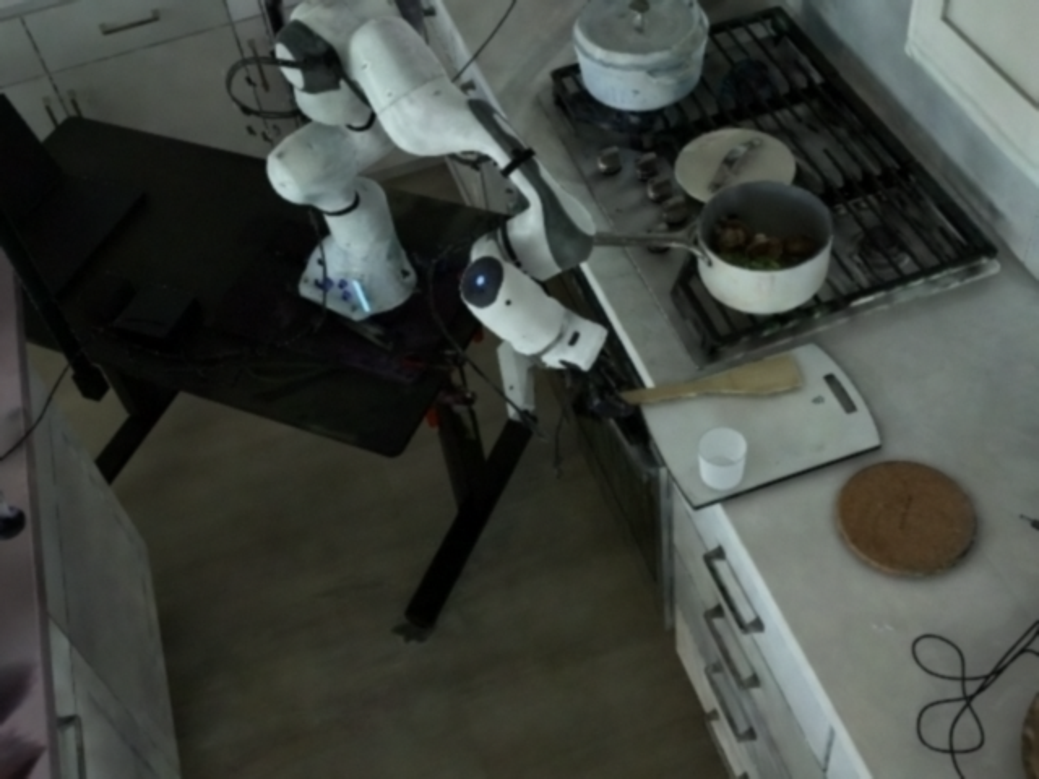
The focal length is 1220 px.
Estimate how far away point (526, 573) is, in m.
2.760
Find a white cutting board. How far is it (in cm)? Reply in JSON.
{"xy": [775, 438], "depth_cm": 175.4}
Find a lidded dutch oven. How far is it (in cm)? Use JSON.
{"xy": [681, 75], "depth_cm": 209.6}
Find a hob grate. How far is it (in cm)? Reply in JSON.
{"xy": [918, 172], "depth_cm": 202.6}
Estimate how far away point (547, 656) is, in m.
2.622
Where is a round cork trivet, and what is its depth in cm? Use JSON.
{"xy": [918, 529], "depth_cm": 163.2}
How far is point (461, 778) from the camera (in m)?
2.468
